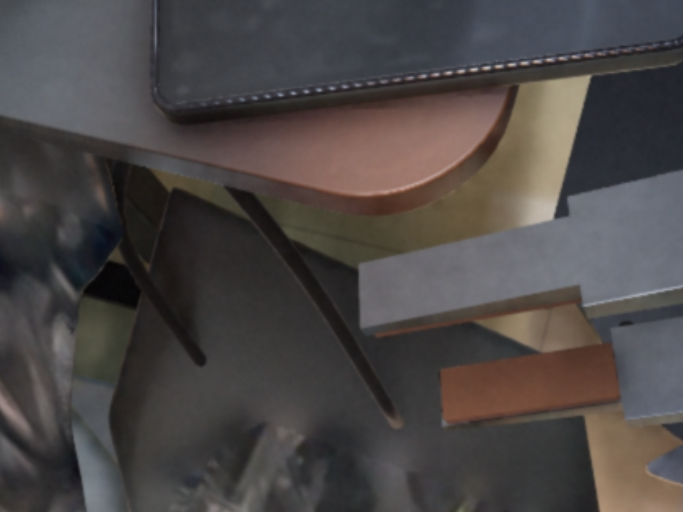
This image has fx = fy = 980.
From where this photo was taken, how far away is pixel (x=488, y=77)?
Somewhere near 11.5 in.

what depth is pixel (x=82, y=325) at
I'd say 44.1 in.

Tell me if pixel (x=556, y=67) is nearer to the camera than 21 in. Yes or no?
Yes.

